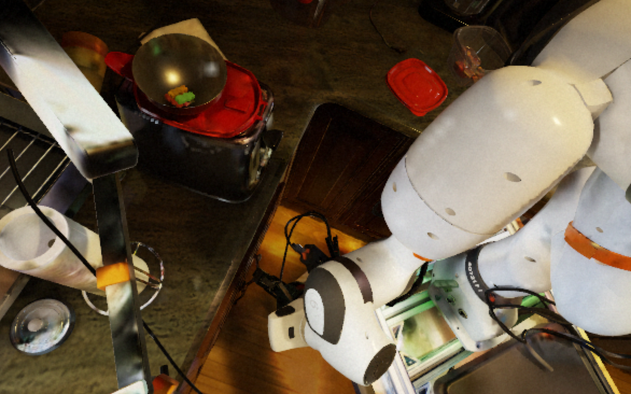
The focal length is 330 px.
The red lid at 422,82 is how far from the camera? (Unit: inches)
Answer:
35.0
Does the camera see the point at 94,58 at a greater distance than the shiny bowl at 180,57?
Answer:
Yep.
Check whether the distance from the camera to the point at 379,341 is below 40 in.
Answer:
Yep.
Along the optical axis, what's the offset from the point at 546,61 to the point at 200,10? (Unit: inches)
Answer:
22.3
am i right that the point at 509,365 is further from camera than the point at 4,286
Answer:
Yep.
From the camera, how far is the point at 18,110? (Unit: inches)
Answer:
20.1
